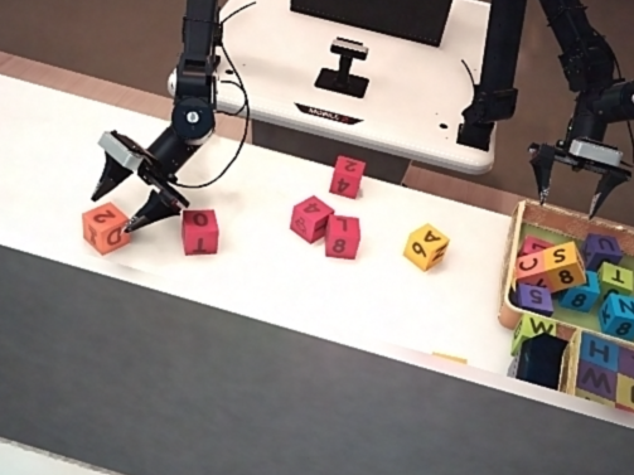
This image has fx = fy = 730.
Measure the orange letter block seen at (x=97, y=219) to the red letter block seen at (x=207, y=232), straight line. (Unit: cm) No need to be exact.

16

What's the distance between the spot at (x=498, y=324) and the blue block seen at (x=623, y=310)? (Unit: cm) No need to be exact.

20

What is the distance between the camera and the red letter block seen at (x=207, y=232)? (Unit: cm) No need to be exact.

111

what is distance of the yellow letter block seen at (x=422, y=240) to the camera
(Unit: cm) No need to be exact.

117

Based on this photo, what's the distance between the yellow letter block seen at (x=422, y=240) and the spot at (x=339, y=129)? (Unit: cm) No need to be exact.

40

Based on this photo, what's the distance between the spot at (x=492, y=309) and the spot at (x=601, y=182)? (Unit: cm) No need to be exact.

28

